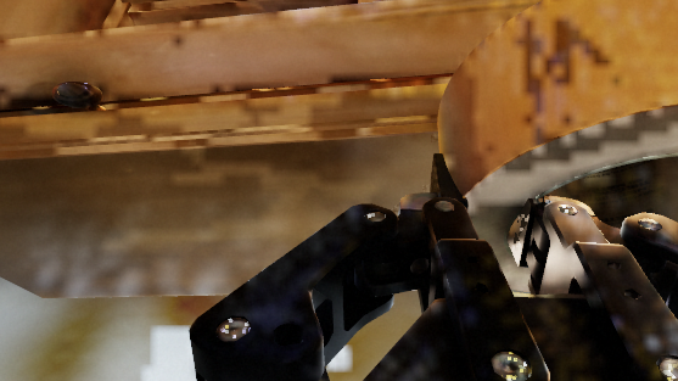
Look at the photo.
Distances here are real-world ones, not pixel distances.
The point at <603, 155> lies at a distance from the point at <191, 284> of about 393mm.
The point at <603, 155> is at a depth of 115mm.
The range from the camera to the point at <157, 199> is 318mm.
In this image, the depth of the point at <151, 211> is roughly 333mm.
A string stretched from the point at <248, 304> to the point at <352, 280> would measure 46mm.
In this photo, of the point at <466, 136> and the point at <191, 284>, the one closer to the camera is the point at <466, 136>.
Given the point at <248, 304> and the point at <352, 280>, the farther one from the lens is the point at <352, 280>.
